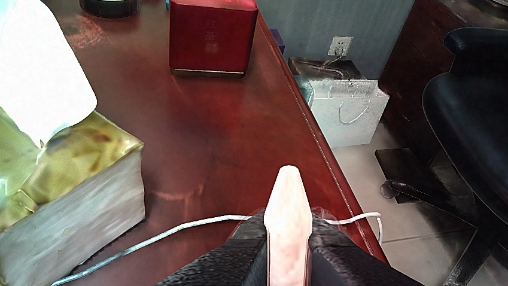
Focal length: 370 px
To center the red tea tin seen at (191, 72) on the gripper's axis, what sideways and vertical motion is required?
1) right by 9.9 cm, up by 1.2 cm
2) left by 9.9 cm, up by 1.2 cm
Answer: 2
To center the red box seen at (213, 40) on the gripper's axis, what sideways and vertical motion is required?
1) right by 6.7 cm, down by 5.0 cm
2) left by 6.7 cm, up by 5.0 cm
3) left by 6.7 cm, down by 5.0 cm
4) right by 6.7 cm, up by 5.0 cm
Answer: 2
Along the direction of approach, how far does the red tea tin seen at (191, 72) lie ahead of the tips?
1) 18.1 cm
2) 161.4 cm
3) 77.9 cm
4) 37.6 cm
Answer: 4
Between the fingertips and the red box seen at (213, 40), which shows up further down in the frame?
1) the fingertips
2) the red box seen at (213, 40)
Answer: 1
